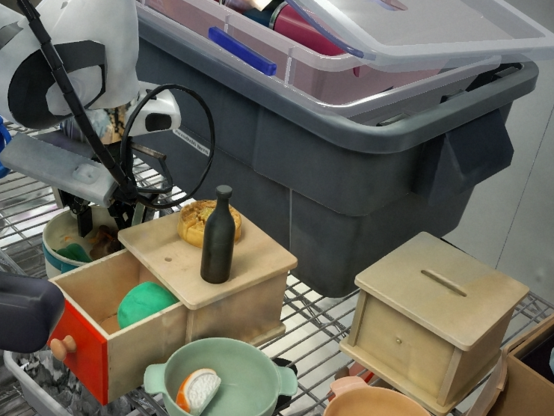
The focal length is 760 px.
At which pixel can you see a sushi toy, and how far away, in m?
[191,399], 0.769 m

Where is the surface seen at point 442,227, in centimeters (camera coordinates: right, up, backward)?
(23.9, -2.8, -109.5)

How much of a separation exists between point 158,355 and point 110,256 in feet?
0.41

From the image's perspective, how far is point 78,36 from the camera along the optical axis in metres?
0.72

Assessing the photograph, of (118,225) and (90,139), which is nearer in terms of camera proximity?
(90,139)

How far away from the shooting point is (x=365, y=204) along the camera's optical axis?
0.87 meters

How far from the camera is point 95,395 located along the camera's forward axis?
30.74 inches

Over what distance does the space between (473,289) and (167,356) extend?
1.143 ft

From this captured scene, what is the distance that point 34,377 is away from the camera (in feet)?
4.70

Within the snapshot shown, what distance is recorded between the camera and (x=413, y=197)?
3.169 feet

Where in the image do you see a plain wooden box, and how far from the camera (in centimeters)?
(411,333), 83.6 centimeters

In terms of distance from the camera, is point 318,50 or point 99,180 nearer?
point 99,180

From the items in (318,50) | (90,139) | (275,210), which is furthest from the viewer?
(275,210)

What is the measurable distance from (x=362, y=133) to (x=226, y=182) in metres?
0.28

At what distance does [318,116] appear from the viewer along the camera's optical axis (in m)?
0.82

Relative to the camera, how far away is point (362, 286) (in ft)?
2.76

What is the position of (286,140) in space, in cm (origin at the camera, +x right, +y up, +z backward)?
(1.1, 7.9, -88.6)

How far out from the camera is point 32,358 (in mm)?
1455

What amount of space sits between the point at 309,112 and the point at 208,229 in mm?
172
